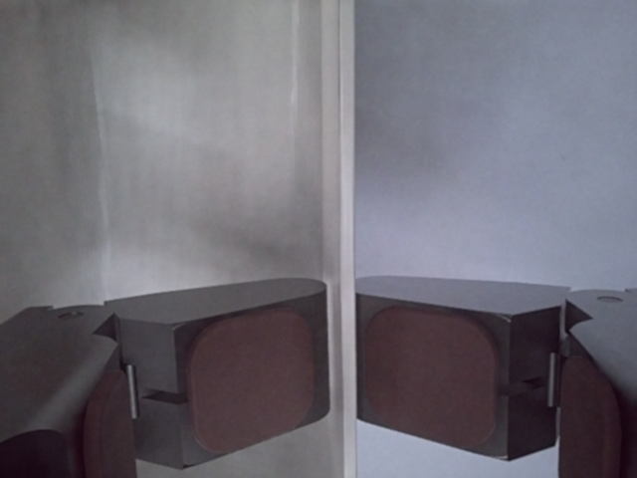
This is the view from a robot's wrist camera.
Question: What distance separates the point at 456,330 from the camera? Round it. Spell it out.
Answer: thirteen centimetres

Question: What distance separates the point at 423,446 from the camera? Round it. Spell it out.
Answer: thirty centimetres

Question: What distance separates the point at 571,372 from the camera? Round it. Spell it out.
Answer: ten centimetres

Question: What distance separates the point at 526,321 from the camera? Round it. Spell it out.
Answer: twelve centimetres

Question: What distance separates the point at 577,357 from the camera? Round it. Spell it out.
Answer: ten centimetres

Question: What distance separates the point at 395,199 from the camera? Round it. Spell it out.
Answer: twenty-seven centimetres

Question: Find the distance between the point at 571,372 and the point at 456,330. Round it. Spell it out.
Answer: three centimetres

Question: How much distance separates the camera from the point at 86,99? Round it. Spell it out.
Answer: nineteen centimetres

